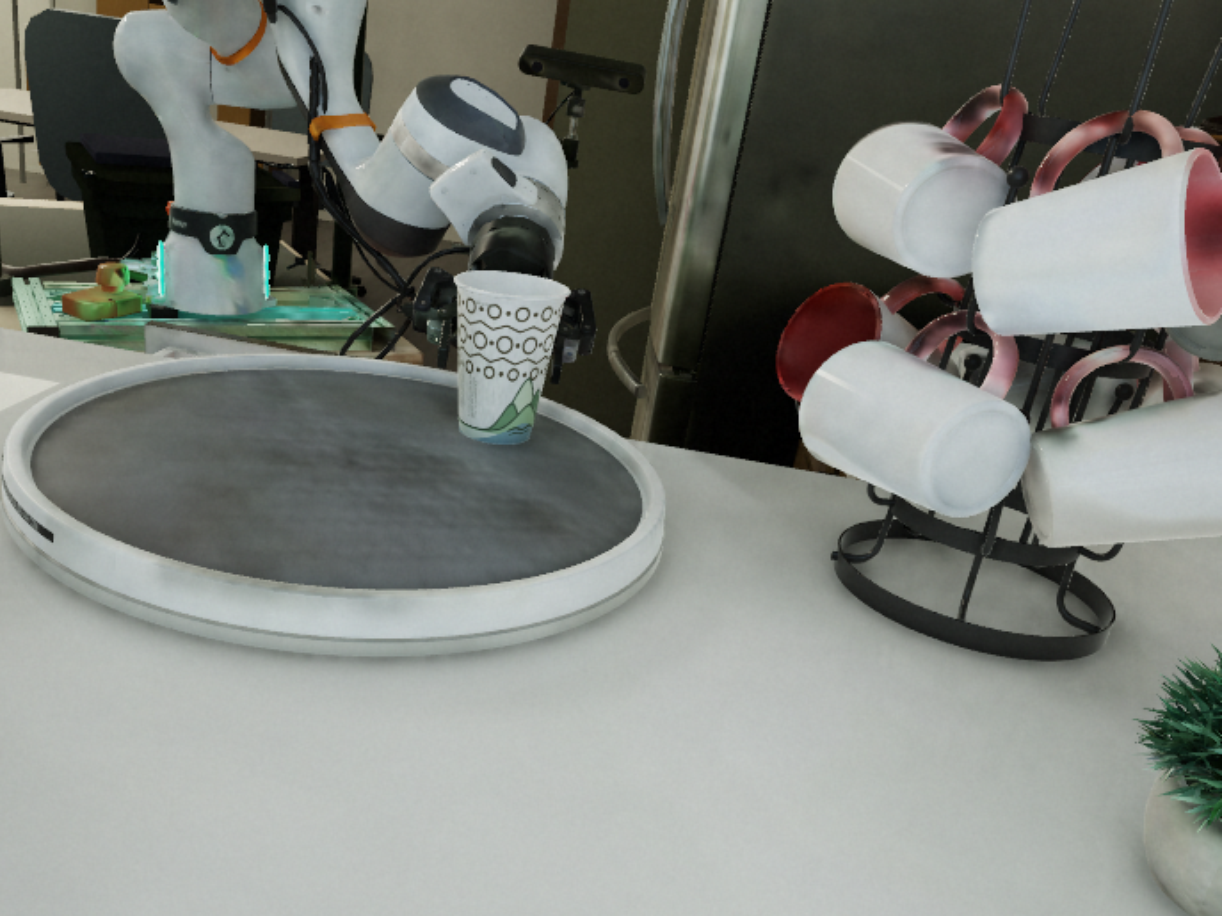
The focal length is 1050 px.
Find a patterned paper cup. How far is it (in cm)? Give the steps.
Pixel: (513, 322)
Edge pixels: (512, 272), (512, 444)
Apparent span = 444 − 272 = 172 px
Physical span ≈ 14.1 cm
Distance from the camera = focal length × physical span ÷ apparent span = 1050 × 14.1 ÷ 172 = 86.1 cm
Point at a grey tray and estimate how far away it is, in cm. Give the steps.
Pixel: (105, 502)
Edge pixels: (0, 481), (665, 529)
Apparent span = √((665 − 0)² + (529 − 481)²) = 667 px
Physical span ≈ 41.2 cm
Distance from the camera = focal length × physical span ÷ apparent span = 1050 × 41.2 ÷ 667 = 64.9 cm
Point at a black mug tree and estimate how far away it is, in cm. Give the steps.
Pixel: (1048, 561)
Edge pixels: (841, 533), (1095, 584)
Apparent span = √((1095 − 841)² + (584 − 533)²) = 259 px
Physical span ≈ 18.2 cm
Distance from the camera = focal length × physical span ÷ apparent span = 1050 × 18.2 ÷ 259 = 73.8 cm
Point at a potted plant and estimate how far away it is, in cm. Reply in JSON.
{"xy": [1190, 753], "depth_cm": 45.1}
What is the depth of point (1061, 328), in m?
0.58
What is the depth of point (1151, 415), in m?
0.59
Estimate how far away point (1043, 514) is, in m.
0.62
